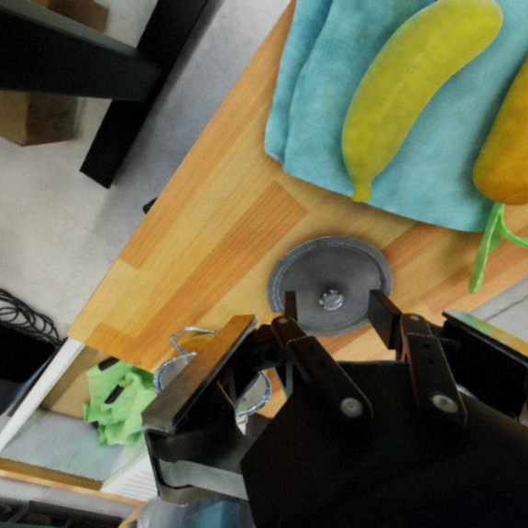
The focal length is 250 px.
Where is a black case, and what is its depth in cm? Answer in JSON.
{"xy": [14, 358], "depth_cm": 88.7}
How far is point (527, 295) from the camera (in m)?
0.192
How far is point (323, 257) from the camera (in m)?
0.180
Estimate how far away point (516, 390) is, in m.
0.097
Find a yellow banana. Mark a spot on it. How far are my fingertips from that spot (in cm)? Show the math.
Where the fingertips would meet: pixel (331, 300), depth ≈ 16.9 cm
Yellow banana: pixel (403, 67), depth ≈ 9.5 cm
Forward = object depth - fingertip depth = 9.5 - 16.9 = -7.4 cm
Right of the fingertips ≈ 1.7 cm
Down from the fingertips ≈ -10.1 cm
Total distance = √(forward² + right² + down²) = √((-7.4)² + 1.7² + (-10.1)²) = 12.6 cm
